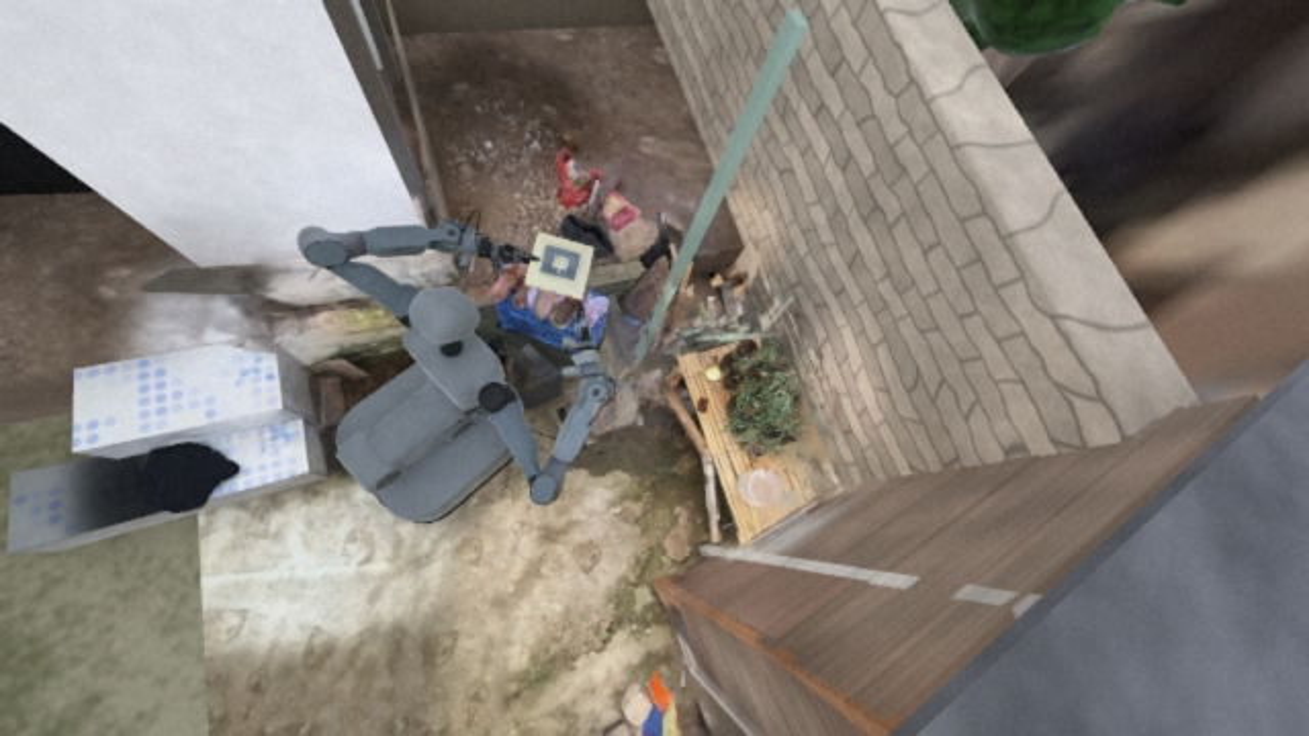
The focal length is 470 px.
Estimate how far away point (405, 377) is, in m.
2.012
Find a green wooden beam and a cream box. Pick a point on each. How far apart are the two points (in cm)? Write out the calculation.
Green wooden beam: at (794, 33), depth ≈ 88.6 cm
Cream box: at (557, 270), depth ≈ 161.6 cm
Offset across the image ≈ 66.3 cm
Depth offset = 161.6 − 88.6 = 73.0 cm
Total distance = √(offset across the image² + depth offset²) = √(66.3² + 73.0²) = 98.6 cm
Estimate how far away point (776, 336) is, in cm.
229.5
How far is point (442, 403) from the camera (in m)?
1.793
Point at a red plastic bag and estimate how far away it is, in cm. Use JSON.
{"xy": [569, 176], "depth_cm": 212.5}
